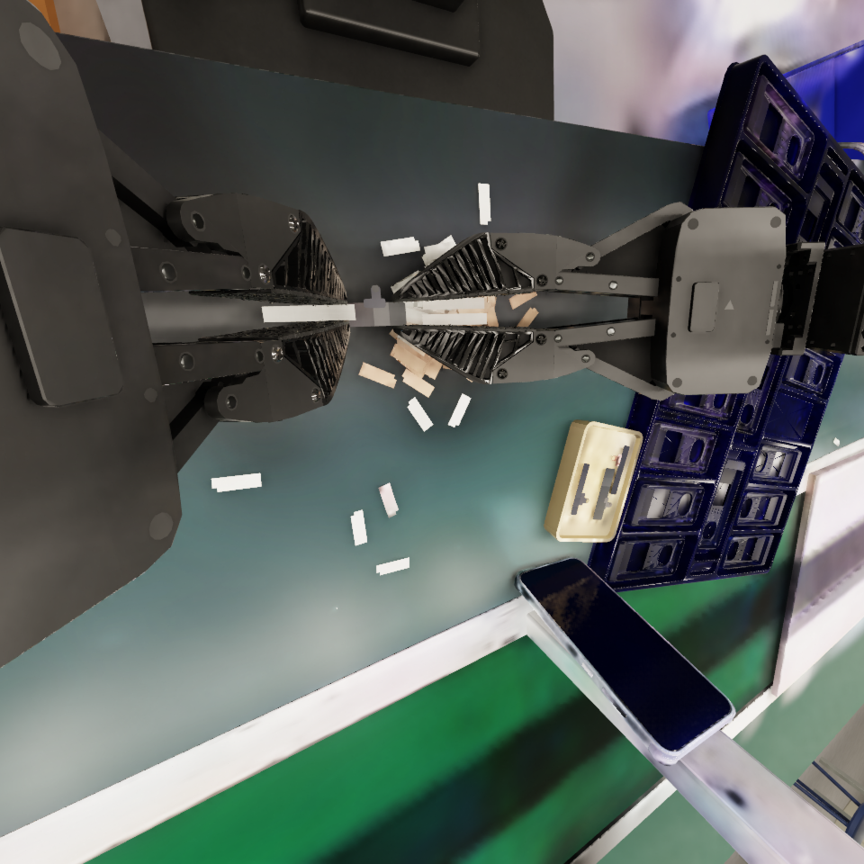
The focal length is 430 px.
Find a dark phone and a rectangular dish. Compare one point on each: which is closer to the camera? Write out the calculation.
Dark phone: pixel (614, 661), depth ≈ 28.8 cm
Rectangular dish: pixel (598, 446), depth ≈ 35.2 cm
Comparison: 28.8 < 35.2
Closer: dark phone
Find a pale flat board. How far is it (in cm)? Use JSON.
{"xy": [834, 596], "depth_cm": 75.2}
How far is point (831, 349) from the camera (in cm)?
18.3
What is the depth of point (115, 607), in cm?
21.7
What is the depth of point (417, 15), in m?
0.58
